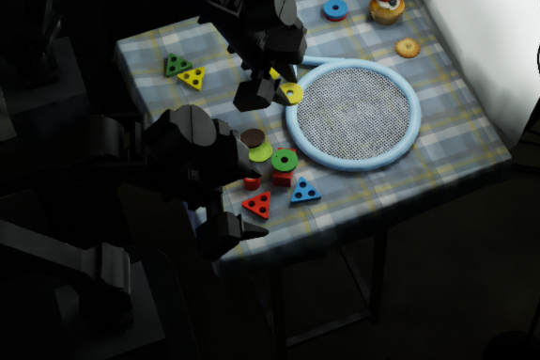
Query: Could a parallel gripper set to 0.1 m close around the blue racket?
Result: No
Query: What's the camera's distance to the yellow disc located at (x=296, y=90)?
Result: About 1.71 m
